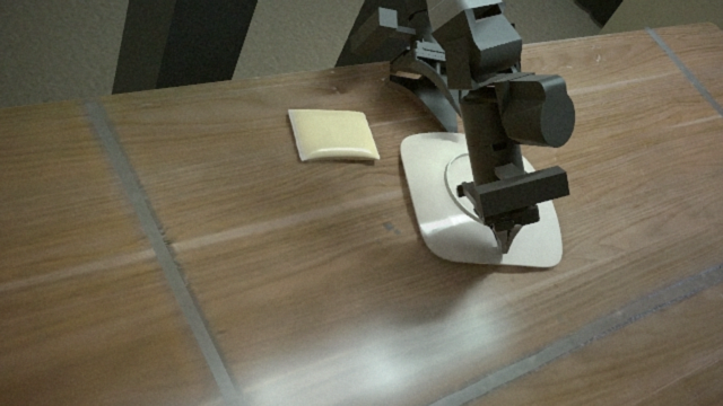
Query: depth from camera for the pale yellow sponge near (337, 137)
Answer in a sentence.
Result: The depth is 39.6 inches.
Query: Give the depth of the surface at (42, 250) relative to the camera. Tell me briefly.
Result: Approximately 30.9 inches.
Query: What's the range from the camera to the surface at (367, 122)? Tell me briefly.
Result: Approximately 42.0 inches.
